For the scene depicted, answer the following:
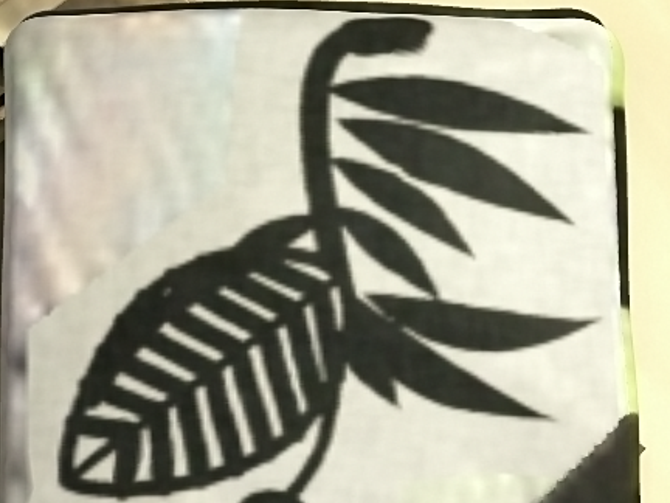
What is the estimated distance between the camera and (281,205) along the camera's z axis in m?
0.112

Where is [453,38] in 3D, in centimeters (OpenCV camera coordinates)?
(1.5, -2.7, 11.5)

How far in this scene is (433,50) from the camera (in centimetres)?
11.4

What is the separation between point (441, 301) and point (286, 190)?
0.077ft

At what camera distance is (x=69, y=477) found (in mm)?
113

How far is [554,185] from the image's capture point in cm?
11.5

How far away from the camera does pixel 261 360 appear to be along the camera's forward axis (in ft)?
0.369

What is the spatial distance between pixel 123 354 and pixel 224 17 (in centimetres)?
4.3

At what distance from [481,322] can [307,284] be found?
0.022 m

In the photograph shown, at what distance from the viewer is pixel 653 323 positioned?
0.190 metres

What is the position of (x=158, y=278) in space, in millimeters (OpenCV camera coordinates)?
(-21, 3, 113)

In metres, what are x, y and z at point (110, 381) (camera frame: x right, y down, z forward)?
(-0.027, 0.016, 0.113)

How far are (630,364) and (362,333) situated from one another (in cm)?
3.4

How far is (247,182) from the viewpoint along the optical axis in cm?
11.2

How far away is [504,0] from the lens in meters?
0.193

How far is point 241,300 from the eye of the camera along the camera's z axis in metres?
0.112

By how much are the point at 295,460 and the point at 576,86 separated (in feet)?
0.190
